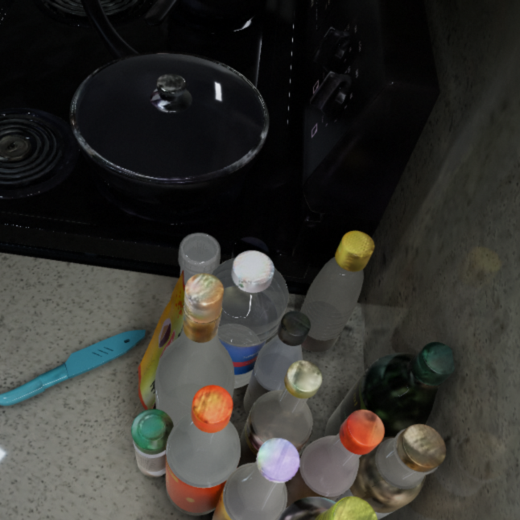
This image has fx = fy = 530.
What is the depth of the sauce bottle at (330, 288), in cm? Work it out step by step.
True size ≈ 5.7 cm
Edges: (313, 280), (357, 302)
Apparent size = √((357 − 313)² + (302 − 280)²) = 49 px
Depth = focal length × true size / apparent size = 530 × 5.7 / 49 = 61.7 cm
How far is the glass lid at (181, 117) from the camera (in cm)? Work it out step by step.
True size ≈ 27.1 cm
Edges: (70, 117), (268, 117)
Apparent size = 268 − 70 = 198 px
Depth = focal length × true size / apparent size = 530 × 27.1 / 198 = 72.5 cm
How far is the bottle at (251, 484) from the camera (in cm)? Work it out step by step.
True size ≈ 5.2 cm
Edges: (231, 474), (286, 504)
Apparent size = √((286 − 231)² + (504 − 474)²) = 63 px
Depth = focal length × true size / apparent size = 530 × 5.2 / 63 = 43.7 cm
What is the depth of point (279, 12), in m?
1.014
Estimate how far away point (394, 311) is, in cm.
61.3
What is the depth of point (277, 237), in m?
0.708
